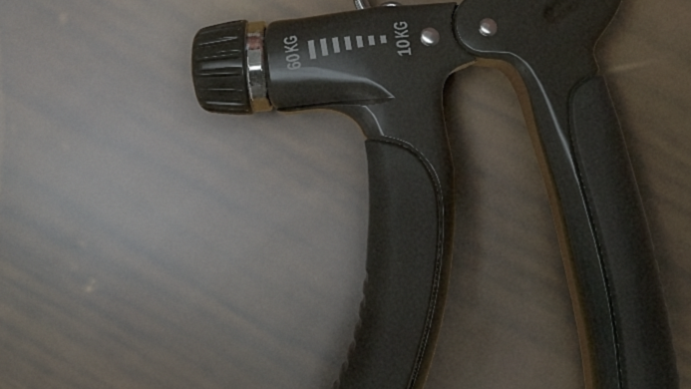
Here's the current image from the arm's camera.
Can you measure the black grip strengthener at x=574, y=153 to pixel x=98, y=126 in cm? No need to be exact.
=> 11
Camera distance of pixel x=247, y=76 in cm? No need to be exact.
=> 21
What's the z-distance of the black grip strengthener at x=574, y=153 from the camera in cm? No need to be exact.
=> 21
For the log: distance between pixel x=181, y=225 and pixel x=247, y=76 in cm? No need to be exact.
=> 4
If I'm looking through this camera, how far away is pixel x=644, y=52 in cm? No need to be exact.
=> 23
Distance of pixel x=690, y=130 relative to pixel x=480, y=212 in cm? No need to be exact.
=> 5
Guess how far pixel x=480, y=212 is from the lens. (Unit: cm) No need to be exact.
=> 23
